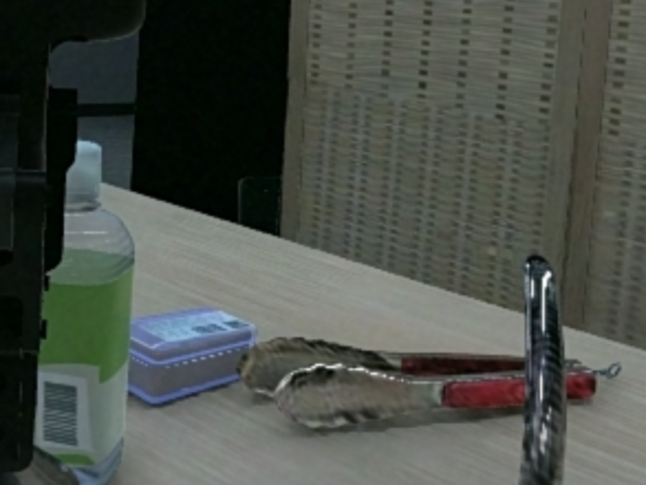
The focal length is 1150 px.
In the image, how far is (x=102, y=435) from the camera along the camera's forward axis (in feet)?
1.650

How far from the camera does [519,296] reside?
1507mm

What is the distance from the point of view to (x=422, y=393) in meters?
0.635

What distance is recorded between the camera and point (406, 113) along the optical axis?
160.0 centimetres

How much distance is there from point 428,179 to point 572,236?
9.24 inches

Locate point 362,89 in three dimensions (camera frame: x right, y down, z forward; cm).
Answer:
(5.7, -22.1, 164.6)

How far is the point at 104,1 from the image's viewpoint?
290 millimetres

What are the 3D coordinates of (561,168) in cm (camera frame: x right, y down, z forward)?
(29.3, -9.2, 143.3)

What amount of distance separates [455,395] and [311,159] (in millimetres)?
1114

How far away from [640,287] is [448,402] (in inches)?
31.50

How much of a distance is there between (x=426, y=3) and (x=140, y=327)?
3.289 ft

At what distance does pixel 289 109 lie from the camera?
5.723 feet

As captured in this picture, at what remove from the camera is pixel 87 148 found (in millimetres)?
482

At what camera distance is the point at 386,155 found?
1637 millimetres

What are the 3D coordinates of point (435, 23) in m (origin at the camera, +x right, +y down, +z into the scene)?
(0.152, -0.297, 1.543)

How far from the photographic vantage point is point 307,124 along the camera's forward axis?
172.8 centimetres
